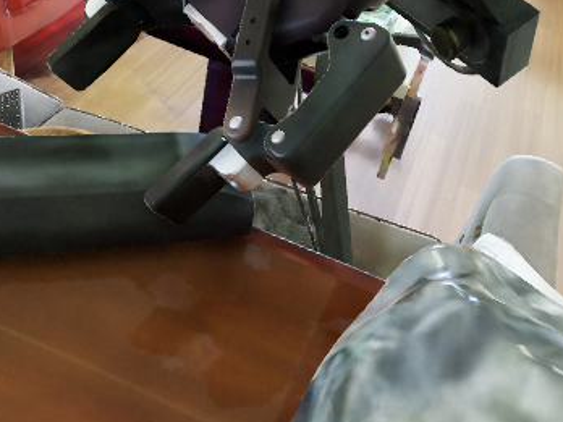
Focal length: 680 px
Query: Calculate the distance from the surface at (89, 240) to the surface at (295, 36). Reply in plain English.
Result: My estimate is 115 mm.
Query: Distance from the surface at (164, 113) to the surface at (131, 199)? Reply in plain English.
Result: Close to 1952 mm.
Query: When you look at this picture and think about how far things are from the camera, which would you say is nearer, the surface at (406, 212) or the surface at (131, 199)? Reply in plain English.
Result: Going with the surface at (131, 199).
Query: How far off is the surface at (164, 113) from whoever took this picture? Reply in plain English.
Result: 2175 mm or so.
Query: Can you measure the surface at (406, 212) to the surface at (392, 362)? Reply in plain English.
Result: About 1900 mm.
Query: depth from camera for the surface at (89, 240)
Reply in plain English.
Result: It's 274 mm away.
